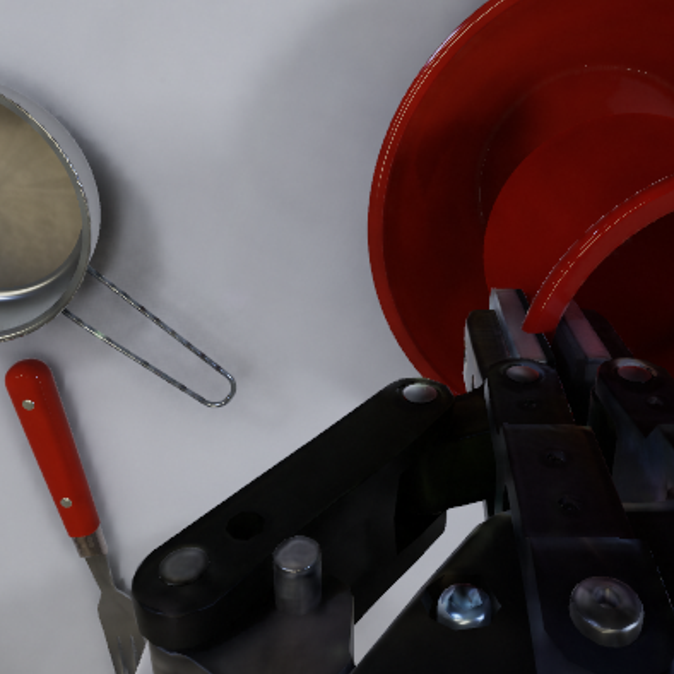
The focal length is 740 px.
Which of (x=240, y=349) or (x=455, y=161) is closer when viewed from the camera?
(x=455, y=161)

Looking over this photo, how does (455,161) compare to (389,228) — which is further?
(455,161)

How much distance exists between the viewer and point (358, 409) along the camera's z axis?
0.12 metres

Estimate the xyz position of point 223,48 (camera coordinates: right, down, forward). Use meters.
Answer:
(-0.040, -0.102, 0.253)

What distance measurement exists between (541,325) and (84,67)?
0.651 ft

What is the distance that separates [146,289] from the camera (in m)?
0.30

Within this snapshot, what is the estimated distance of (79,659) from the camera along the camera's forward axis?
1.284 feet

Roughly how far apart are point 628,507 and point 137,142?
0.744ft

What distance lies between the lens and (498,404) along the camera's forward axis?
11.6 centimetres

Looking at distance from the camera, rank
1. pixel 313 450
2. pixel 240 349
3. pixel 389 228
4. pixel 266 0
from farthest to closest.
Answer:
pixel 240 349, pixel 266 0, pixel 389 228, pixel 313 450

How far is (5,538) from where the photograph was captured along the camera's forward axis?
0.36 m

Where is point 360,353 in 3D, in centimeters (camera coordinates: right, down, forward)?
(1.0, 0.6, 30.6)

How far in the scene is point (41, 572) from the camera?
0.37 m

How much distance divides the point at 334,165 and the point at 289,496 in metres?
0.19

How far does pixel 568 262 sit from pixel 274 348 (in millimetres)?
186

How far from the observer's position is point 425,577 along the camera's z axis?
359 mm

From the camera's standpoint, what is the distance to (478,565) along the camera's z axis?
8.8 cm
